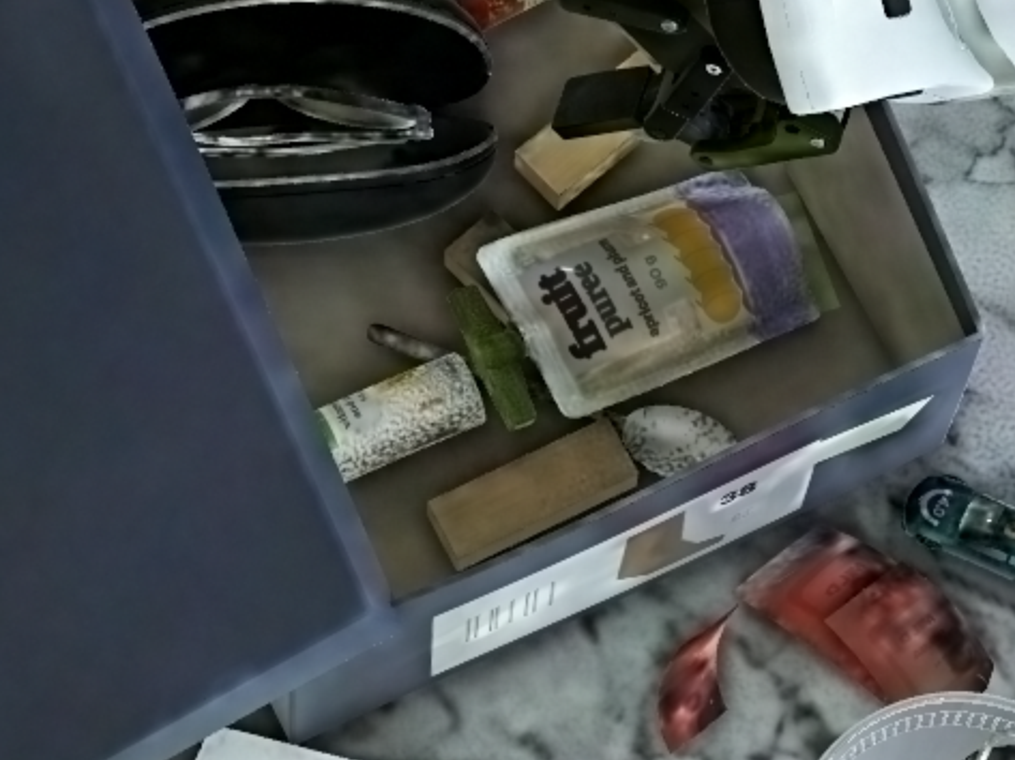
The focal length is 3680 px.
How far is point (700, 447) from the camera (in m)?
1.379
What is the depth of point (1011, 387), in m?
1.402
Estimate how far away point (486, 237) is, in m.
1.392
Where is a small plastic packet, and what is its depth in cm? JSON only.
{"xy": [679, 284], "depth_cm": 136.8}
